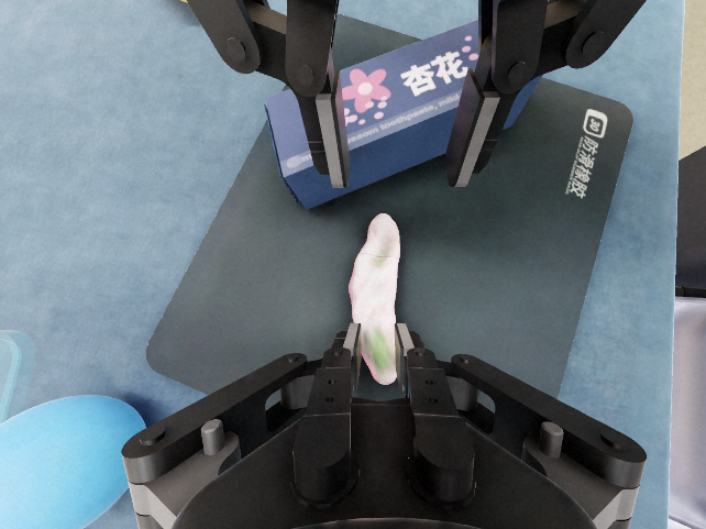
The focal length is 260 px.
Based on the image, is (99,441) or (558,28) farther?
(99,441)

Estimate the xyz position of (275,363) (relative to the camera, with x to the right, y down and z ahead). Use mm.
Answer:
(-30, 41, 103)

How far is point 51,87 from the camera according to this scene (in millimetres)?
233

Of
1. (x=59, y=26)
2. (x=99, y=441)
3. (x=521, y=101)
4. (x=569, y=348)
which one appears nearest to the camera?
(x=99, y=441)

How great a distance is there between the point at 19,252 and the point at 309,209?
202mm

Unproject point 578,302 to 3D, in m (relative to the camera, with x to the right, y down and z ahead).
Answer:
(0.146, 0.026, 0.151)

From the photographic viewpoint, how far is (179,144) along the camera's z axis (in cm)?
21.0

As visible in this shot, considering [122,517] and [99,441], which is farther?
[122,517]

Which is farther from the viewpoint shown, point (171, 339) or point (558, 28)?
point (171, 339)

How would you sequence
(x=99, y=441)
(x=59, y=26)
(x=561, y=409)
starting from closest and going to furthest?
(x=561, y=409) → (x=99, y=441) → (x=59, y=26)

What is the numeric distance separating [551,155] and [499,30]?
0.483ft

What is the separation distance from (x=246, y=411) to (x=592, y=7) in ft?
0.491

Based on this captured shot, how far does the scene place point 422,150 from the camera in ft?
0.564

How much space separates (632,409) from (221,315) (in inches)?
10.31

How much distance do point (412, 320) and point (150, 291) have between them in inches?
6.90

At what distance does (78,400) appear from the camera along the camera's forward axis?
134 mm

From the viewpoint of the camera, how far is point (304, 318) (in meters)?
0.165

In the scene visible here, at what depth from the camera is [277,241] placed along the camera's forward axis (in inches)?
7.11

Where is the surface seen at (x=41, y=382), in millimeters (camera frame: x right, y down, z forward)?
(-195, 77, 173)

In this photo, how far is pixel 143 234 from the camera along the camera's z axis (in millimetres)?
193

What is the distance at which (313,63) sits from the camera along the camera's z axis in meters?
0.083

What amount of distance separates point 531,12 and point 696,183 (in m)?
0.449

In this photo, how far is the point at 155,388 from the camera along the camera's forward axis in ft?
0.542
